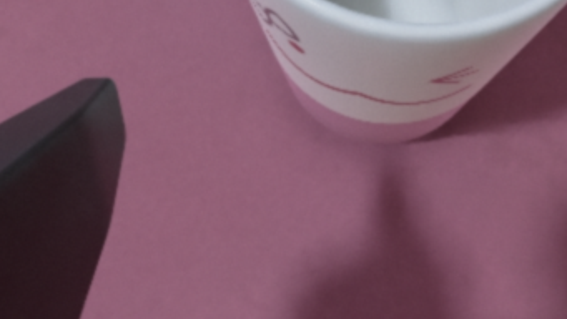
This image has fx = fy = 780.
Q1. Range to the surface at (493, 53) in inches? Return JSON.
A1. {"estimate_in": 5.7}

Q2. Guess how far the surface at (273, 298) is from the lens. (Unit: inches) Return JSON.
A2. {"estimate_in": 9.0}

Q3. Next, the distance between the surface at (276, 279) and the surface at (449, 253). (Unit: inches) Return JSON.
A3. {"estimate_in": 2.0}

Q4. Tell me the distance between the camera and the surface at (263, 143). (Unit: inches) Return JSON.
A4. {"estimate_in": 9.5}

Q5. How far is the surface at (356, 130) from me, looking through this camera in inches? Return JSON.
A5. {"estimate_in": 8.6}

